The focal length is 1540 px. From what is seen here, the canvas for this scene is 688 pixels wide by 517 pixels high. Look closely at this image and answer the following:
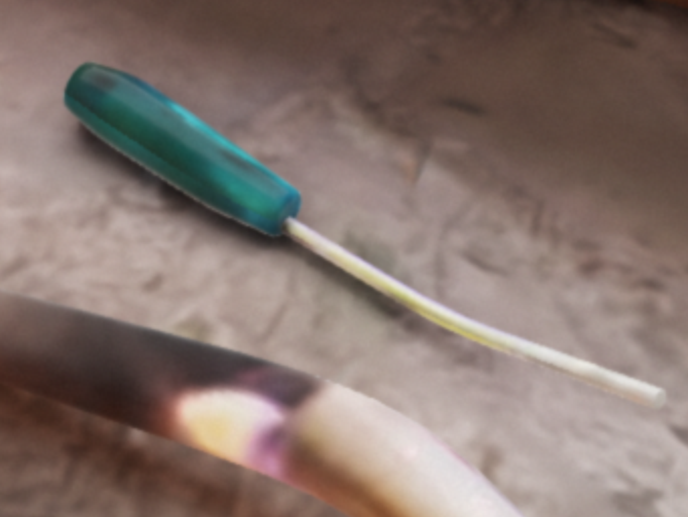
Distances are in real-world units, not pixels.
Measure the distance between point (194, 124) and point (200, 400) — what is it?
0.421 feet

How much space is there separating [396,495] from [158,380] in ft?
0.236

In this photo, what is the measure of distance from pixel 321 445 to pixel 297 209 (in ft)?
0.406

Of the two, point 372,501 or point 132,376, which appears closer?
point 372,501

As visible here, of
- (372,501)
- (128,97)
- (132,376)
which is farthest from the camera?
(128,97)

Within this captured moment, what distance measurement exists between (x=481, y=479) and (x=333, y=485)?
0.121 ft

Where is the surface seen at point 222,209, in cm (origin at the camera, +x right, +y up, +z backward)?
(-3.8, 1.6, -49.0)

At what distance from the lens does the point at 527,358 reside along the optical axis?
1.425ft

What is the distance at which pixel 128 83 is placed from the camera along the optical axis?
508 mm

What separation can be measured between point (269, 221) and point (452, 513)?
5.53 inches

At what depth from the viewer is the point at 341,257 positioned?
476 millimetres

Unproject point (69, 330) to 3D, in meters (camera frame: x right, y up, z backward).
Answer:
(-0.074, -0.019, -0.417)

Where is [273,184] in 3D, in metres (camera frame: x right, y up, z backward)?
(-0.022, 0.023, -0.484)

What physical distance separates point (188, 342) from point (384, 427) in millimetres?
61

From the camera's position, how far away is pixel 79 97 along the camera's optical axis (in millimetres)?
511

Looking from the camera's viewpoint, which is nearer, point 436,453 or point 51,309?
point 436,453

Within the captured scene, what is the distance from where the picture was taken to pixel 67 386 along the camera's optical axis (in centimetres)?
41.4

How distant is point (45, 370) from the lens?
416mm

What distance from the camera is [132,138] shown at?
1.644ft

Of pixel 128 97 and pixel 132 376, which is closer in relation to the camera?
pixel 132 376

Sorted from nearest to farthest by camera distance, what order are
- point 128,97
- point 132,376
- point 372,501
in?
point 372,501 < point 132,376 < point 128,97

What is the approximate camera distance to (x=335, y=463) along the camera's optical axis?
0.383 m

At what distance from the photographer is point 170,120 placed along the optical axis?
0.498 meters
